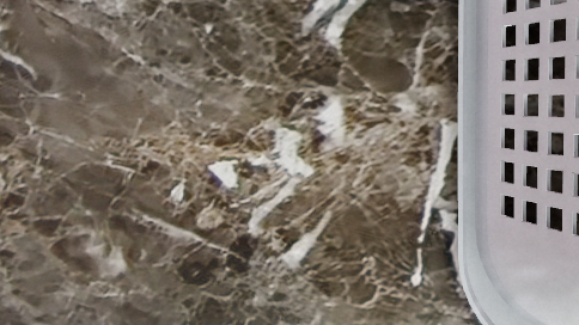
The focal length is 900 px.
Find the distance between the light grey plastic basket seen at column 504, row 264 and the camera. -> 11.1in
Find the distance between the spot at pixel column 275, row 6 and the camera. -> 11.6in
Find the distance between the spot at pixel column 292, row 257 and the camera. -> 11.8in
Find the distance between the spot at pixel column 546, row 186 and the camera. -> 10.0in
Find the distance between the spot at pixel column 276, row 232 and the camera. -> 11.8in
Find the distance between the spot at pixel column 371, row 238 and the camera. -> 11.8in
